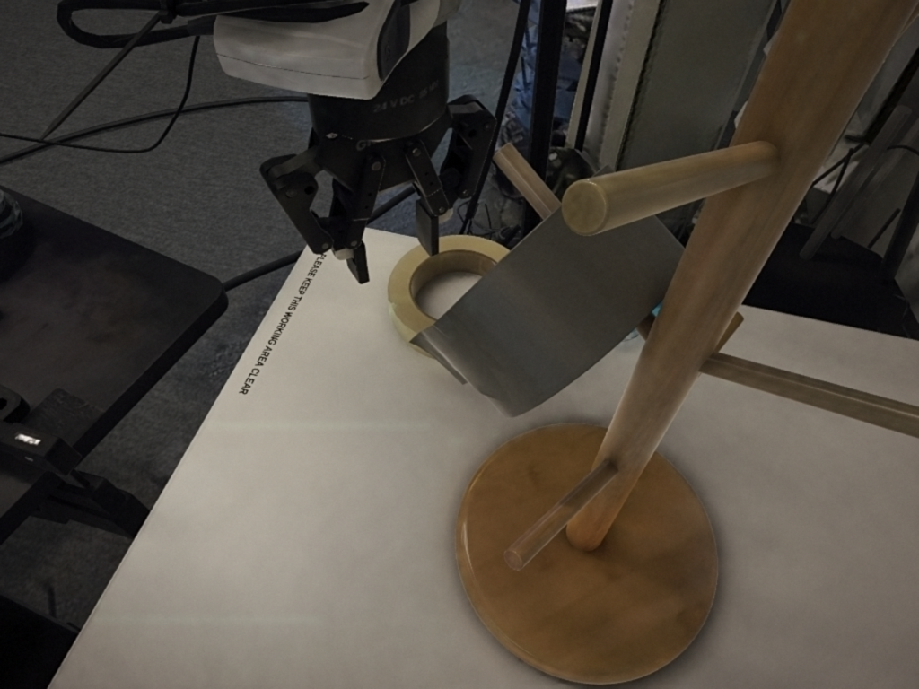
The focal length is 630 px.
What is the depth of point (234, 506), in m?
0.42
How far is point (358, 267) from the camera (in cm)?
41.0
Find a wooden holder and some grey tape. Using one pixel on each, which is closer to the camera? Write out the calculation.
Wooden holder: at (554, 548), depth ≈ 39.2 cm
Grey tape: at (579, 287), depth ≈ 21.6 cm
Compare the depths: 21.6 < 39.2
Closer to the camera: grey tape
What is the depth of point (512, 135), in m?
1.72
